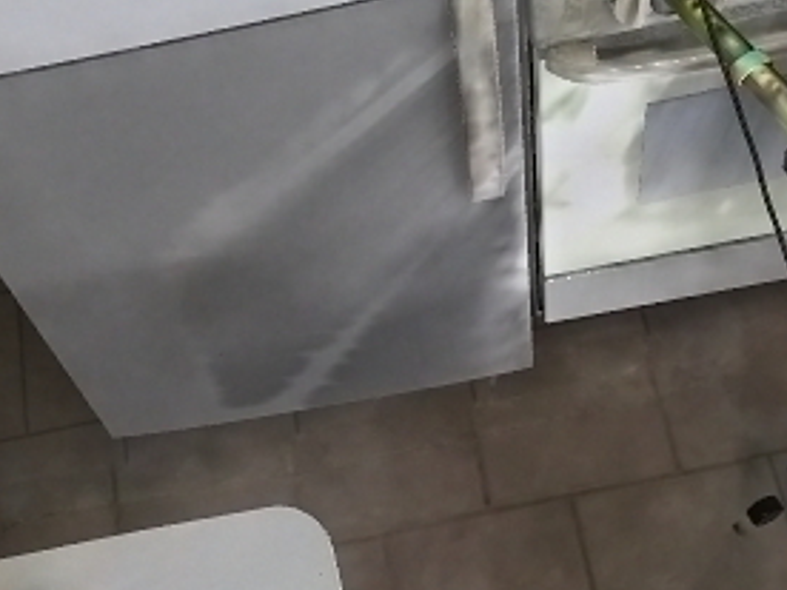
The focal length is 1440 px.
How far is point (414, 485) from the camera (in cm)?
239.8
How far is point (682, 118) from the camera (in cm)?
189.4
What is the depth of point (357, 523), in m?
2.393
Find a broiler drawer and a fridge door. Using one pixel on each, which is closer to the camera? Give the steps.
Broiler drawer: pixel (765, 260), depth ≈ 227.4 cm
Fridge door: pixel (220, 237), depth ≈ 190.5 cm
Compare the depths: 190.5 < 227.4
Answer: fridge door
